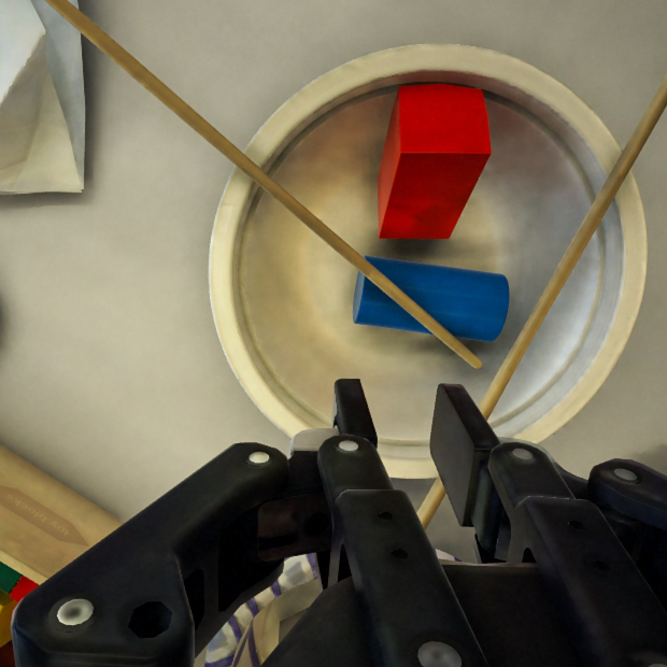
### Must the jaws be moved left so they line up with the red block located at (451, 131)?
no

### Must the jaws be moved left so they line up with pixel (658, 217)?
no

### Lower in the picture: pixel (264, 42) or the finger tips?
the finger tips

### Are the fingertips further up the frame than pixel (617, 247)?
no

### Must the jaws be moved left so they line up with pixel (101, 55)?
yes

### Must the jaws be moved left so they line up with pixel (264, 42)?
yes

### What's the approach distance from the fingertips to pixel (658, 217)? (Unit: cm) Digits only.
11.8

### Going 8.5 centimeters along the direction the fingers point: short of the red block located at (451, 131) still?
no

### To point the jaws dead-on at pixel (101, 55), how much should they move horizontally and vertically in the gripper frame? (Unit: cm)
left by 10.9 and up by 10.3

